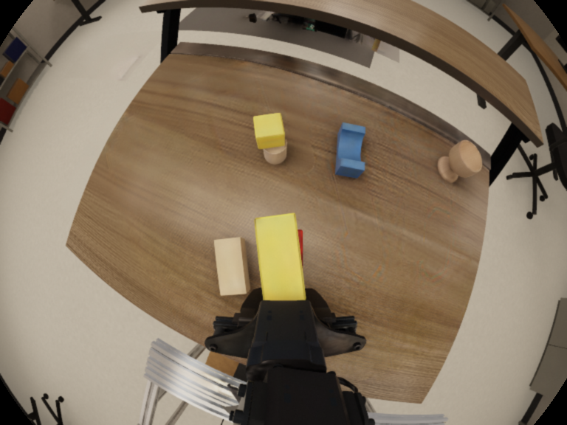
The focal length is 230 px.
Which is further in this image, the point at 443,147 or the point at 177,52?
the point at 177,52

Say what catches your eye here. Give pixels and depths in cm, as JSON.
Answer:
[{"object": "yellow rectangular block", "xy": [276, 281], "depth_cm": 14.6}, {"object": "blue arch", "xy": [346, 131], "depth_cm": 25.9}, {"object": "wooden cylinder", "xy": [277, 157], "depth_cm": 25.8}, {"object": "wooden block", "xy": [227, 260], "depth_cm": 22.8}, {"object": "wooden egg cup", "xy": [461, 160], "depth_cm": 22.1}]

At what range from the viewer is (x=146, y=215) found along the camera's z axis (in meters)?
0.268

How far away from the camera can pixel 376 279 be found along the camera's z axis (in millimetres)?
252

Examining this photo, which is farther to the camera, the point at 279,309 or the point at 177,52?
the point at 177,52

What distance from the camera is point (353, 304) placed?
0.811 ft

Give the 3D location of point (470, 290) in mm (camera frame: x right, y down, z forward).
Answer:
(282, 118, 245)

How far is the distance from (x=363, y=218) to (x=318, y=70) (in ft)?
0.779

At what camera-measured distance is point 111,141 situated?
29.1 centimetres

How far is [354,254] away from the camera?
0.847ft

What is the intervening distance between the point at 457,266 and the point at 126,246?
1.540 feet

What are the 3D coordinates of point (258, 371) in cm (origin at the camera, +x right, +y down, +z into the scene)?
(-1.0, 6.3, 7.4)

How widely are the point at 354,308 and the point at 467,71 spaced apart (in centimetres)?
31.8

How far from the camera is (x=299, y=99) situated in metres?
0.297

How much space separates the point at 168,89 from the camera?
30.6 centimetres

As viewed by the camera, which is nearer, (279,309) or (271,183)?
(279,309)

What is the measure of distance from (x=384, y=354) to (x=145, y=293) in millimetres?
323

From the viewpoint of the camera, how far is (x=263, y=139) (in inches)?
8.88
